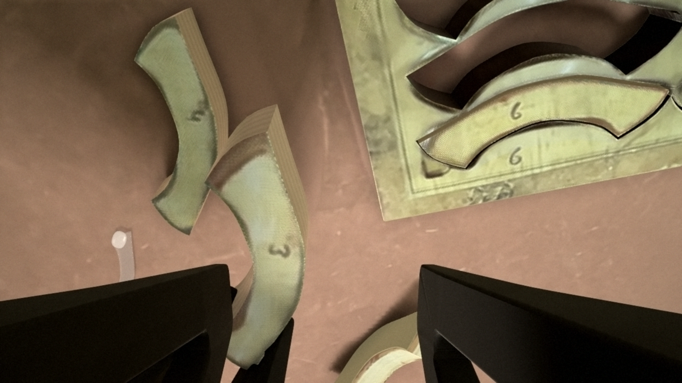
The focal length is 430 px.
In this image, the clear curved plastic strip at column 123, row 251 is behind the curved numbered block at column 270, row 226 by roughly 106 millimeters.
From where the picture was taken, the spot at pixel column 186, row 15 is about 161 millimeters away.
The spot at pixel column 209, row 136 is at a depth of 176 millimeters.
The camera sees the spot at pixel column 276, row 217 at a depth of 122 millimeters.
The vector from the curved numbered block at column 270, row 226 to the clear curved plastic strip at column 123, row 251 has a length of 145 millimeters.
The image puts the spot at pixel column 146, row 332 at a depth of 50 millimeters.
